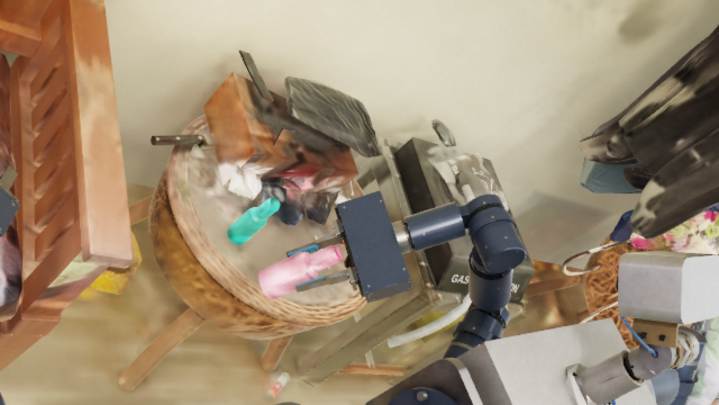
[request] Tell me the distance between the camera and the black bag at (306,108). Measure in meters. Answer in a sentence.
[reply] The black bag at (306,108) sits 1.60m from the camera.
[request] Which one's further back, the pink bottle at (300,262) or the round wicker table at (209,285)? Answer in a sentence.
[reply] Of the pair the pink bottle at (300,262) and the round wicker table at (209,285), the one farther out is the round wicker table.
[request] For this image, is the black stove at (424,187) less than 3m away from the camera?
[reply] yes
